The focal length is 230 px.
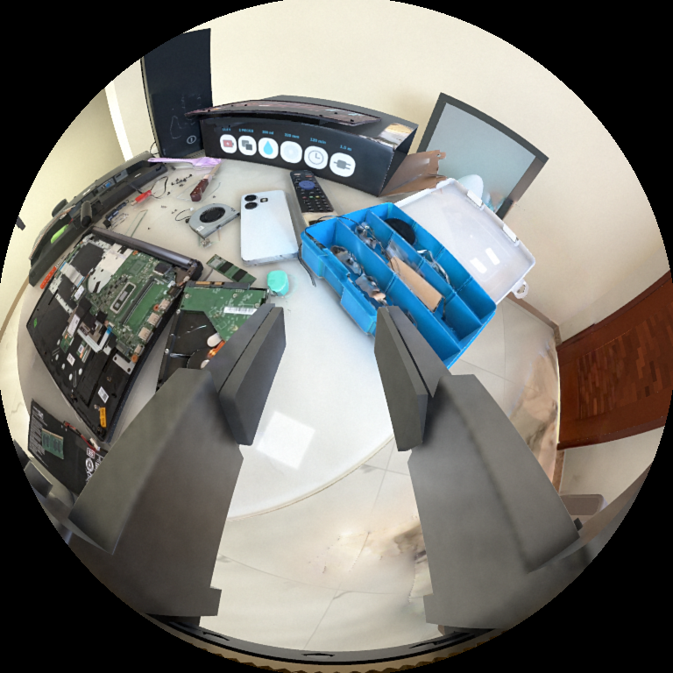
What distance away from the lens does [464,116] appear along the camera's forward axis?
0.571 meters

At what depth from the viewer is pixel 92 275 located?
0.220m

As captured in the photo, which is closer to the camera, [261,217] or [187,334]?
[187,334]

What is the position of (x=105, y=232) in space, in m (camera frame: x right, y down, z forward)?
(-0.418, -0.188, 0.245)

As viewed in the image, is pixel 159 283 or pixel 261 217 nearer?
pixel 159 283

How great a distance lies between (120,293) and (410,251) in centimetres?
38.8

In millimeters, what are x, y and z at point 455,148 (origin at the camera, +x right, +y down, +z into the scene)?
(536, -849, 722)

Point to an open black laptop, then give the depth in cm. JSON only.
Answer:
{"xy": [101, 327], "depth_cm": 19.3}

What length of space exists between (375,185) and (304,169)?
0.146 m

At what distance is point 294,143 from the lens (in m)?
0.331

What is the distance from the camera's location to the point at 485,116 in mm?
518

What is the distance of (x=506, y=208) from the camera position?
2.699 ft

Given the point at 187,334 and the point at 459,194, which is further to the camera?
the point at 459,194

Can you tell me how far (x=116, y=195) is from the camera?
280mm

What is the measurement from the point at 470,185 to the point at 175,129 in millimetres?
1042

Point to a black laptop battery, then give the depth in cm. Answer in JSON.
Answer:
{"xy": [101, 453], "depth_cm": 14.2}

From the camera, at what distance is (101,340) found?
19.0 centimetres

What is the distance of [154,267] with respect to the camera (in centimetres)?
23.5

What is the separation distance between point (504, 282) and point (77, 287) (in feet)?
2.227

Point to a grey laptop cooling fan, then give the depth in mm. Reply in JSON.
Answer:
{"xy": [218, 218], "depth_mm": 299}
